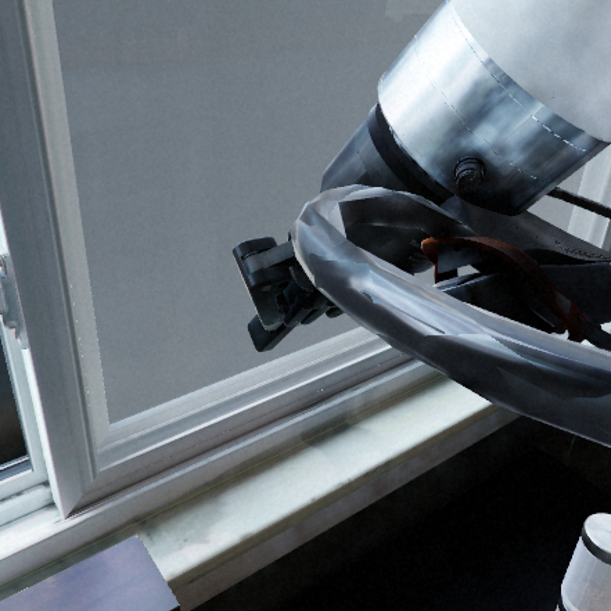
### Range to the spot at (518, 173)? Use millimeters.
Somewhere near 241mm.

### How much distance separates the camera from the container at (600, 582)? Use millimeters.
530mm.

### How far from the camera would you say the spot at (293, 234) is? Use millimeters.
The depth is 129mm.

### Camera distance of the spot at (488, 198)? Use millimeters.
Around 251mm.

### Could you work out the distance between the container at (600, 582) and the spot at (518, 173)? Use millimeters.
It comes to 431mm.

